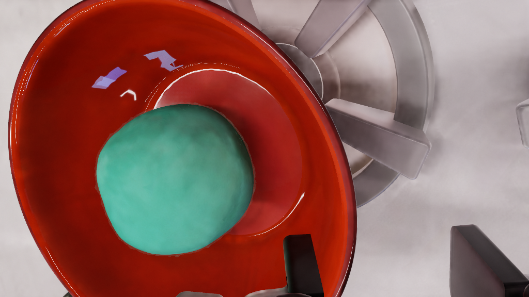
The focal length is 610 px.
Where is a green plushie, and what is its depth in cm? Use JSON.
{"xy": [150, 197], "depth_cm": 23.4}
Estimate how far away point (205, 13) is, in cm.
20.8
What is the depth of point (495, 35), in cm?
24.5
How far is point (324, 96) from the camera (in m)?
0.269
